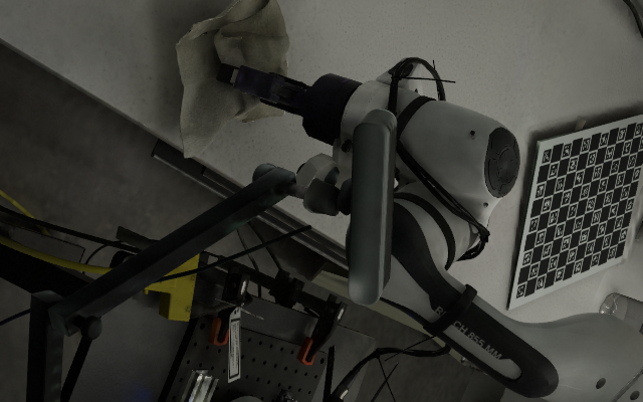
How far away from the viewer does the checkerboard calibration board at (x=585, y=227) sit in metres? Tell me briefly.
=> 2.28 meters, roughly.
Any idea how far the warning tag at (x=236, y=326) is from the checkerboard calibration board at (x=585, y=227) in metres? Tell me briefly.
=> About 0.84 meters apart.
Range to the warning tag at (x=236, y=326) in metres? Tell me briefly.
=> The depth is 1.68 meters.
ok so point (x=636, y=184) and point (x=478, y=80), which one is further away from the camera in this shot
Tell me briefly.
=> That's point (x=636, y=184).
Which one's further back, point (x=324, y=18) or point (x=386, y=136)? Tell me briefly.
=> Farther: point (x=324, y=18)
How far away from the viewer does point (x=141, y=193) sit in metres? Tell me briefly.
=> It's 2.67 meters away.
